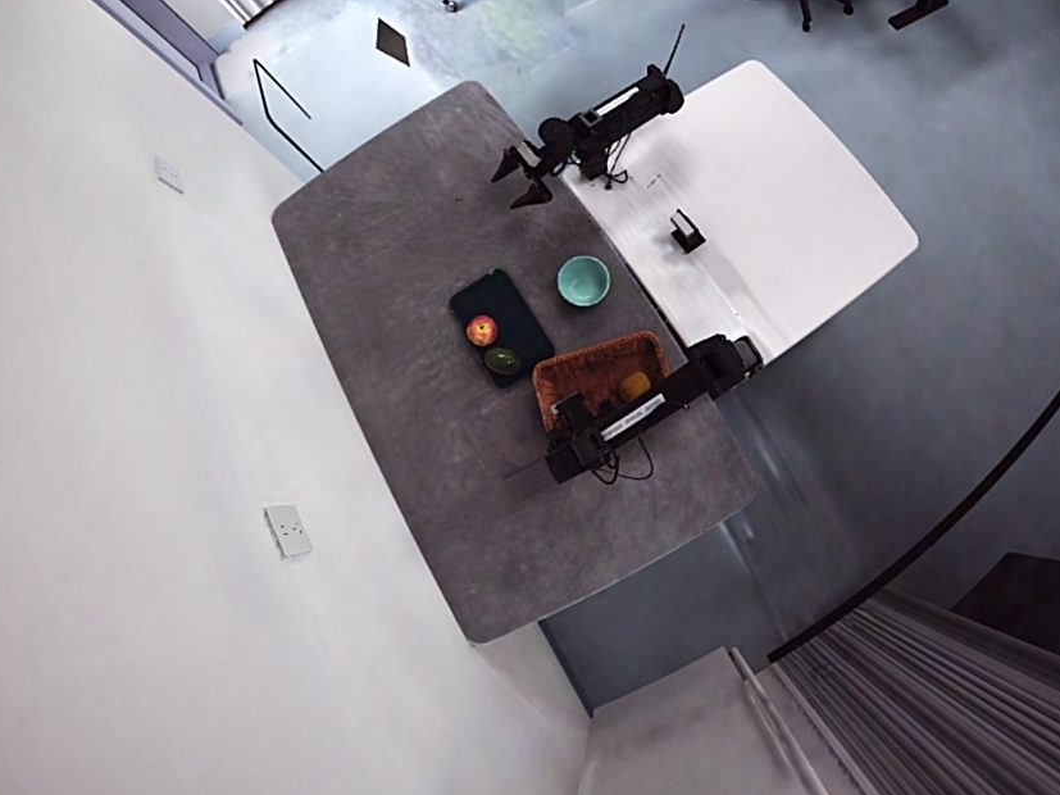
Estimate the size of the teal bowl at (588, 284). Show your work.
True size ≈ 12.0 cm
Opposite edges: (557, 281), (608, 281)
Size in pixels = 608 - 557 = 51 px
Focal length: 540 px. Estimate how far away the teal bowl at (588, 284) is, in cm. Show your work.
Depth = focal length × true size / size in pixels = 540 × 12.0 / 51 = 127.1 cm
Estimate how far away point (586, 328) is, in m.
1.225
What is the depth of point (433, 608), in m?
1.133
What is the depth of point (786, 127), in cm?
111.8
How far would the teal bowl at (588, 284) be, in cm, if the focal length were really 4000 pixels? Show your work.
Depth = focal length × true size / size in pixels = 4000 × 12.0 / 51 = 941.2 cm
